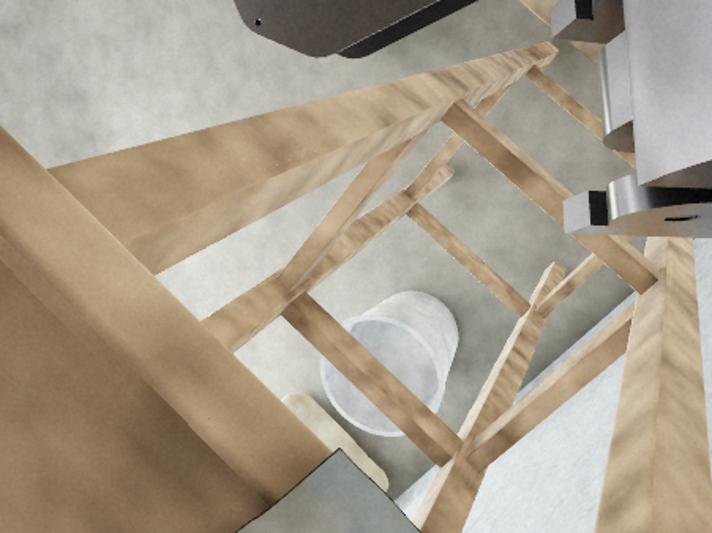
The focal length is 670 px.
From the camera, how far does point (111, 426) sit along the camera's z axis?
15.1 centimetres

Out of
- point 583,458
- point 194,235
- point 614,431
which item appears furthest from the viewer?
point 583,458

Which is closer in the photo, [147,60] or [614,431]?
[614,431]

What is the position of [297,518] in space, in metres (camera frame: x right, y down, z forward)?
(-0.012, 0.050, 0.135)

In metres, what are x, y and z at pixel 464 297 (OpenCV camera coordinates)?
(0.264, 0.075, 1.652)

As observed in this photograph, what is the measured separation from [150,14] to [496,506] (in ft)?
4.782

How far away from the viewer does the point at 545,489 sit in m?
1.041

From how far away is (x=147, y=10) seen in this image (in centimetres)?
175.8

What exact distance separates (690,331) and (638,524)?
0.824 ft

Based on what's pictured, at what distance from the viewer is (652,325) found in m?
0.466

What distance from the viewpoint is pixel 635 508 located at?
0.275m

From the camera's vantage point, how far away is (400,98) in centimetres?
46.2

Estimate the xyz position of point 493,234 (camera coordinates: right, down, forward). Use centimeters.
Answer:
(32.0, -7.6, 158.6)

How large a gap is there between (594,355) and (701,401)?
207mm

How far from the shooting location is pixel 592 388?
4.024ft

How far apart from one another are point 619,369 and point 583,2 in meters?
1.217

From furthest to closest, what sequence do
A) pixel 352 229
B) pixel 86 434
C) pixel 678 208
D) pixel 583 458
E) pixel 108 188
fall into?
1. pixel 583 458
2. pixel 352 229
3. pixel 108 188
4. pixel 86 434
5. pixel 678 208

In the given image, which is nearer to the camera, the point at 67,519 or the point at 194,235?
the point at 67,519

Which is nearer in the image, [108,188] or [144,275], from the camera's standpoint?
[144,275]

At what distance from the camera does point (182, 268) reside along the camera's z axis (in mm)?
1939

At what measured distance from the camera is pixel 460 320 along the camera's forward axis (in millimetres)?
1673

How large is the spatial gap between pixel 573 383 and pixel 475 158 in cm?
101.4

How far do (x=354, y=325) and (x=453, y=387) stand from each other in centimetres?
33.3
